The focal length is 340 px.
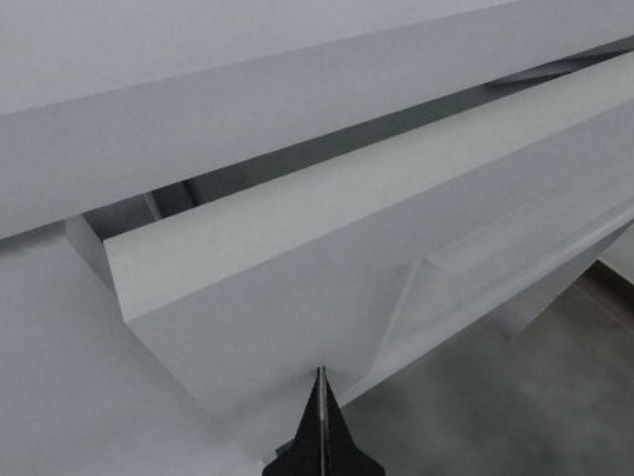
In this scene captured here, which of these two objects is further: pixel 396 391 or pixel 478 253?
pixel 396 391

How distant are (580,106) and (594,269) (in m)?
1.030

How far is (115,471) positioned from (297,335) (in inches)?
3.87

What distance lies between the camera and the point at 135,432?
4.17 inches

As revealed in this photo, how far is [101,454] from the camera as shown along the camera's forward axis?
0.104 metres

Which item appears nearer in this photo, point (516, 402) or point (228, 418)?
point (228, 418)

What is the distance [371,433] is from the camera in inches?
27.09

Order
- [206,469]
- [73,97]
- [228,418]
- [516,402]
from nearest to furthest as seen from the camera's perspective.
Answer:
[73,97]
[228,418]
[206,469]
[516,402]

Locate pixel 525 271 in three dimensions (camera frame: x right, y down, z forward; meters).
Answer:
(0.107, 0.017, 0.175)

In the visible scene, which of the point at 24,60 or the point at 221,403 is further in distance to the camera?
the point at 221,403

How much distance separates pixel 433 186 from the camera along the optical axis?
6.2cm

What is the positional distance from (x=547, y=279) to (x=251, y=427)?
0.729m

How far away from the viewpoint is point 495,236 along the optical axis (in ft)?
0.370

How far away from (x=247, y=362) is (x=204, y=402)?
0.014 meters

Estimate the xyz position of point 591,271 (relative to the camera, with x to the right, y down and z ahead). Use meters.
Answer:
(0.708, 0.087, 0.882)

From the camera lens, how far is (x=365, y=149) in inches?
2.73

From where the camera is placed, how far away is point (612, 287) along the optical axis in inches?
33.58

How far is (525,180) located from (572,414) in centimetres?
89.0

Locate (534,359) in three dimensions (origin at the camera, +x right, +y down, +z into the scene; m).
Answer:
(0.507, 0.285, 0.795)

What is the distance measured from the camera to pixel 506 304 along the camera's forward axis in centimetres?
78.1

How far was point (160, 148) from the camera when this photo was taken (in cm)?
4.7

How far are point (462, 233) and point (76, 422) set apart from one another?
10.9 centimetres

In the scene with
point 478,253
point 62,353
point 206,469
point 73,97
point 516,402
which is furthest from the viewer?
point 516,402
